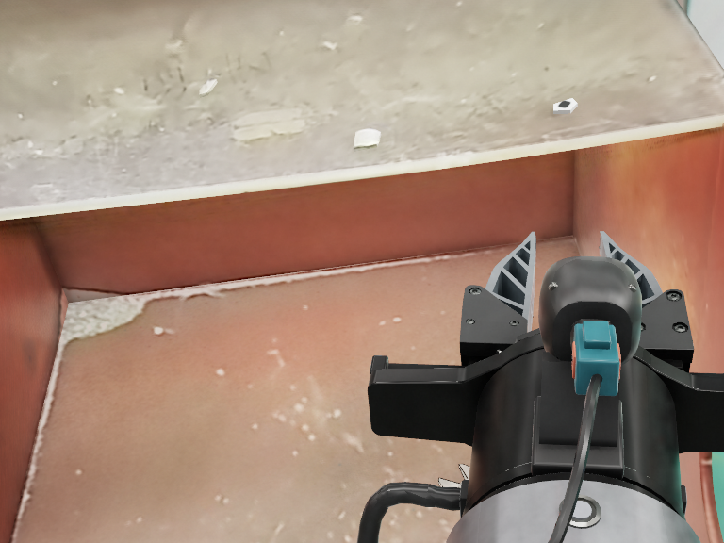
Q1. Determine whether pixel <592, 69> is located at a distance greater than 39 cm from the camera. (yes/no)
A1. yes

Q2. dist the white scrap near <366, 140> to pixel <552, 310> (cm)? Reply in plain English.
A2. Around 22.3 cm, point to point.

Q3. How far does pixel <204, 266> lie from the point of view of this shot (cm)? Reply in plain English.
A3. Close to 89.5 cm.

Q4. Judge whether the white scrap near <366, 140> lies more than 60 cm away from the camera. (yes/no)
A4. no

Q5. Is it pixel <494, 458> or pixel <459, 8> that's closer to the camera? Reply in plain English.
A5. Pixel <494, 458> is closer.

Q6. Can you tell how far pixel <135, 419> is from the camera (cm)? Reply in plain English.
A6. Estimated at 79.3 cm.

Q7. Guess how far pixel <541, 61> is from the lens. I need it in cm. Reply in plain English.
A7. 55.1 cm from the camera.

